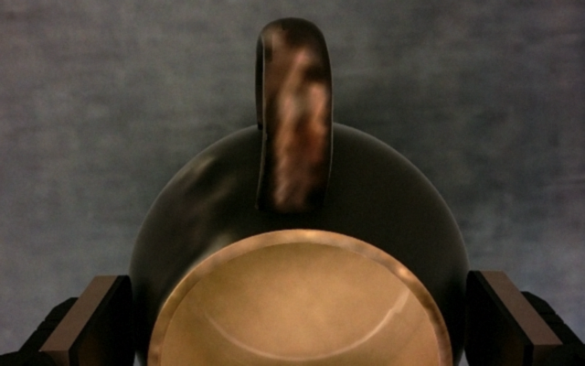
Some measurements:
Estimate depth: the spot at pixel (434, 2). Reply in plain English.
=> Looks like 7.6 in.
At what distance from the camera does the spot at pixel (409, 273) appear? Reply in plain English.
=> I'd say 4.9 in.
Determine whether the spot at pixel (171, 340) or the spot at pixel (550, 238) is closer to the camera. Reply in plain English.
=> Closer: the spot at pixel (171, 340)
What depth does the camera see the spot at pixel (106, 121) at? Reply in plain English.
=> Approximately 8.0 in.
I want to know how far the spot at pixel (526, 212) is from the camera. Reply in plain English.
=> Its depth is about 8.3 in.
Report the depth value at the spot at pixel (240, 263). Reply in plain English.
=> Close to 7.6 in.
